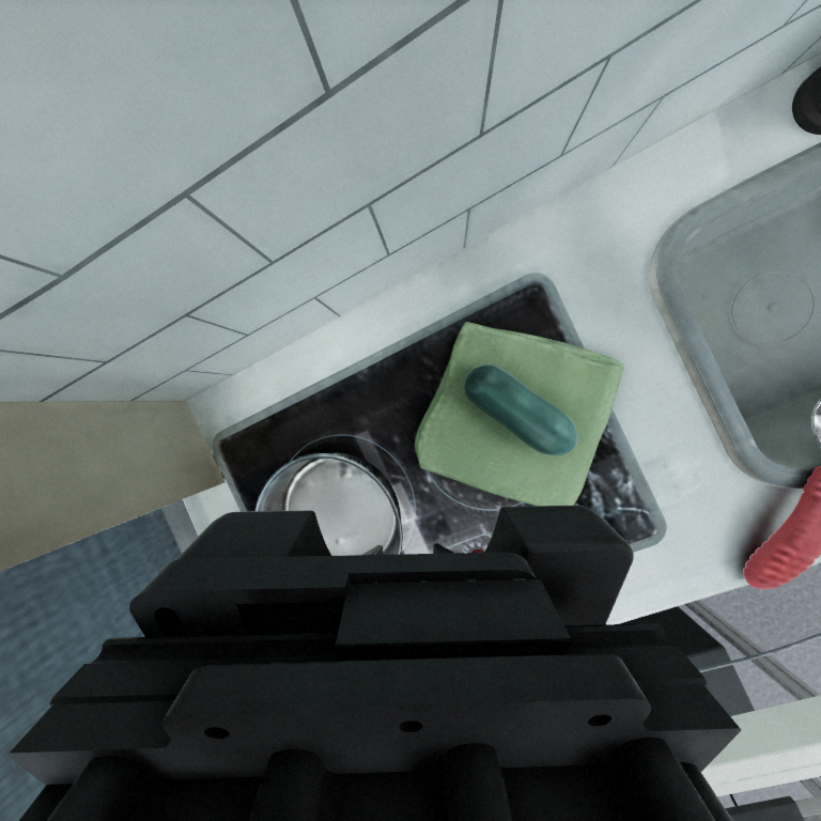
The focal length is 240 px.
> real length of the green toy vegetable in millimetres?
69 millimetres
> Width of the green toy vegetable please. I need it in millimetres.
25 millimetres
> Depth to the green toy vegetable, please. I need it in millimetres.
131 millimetres
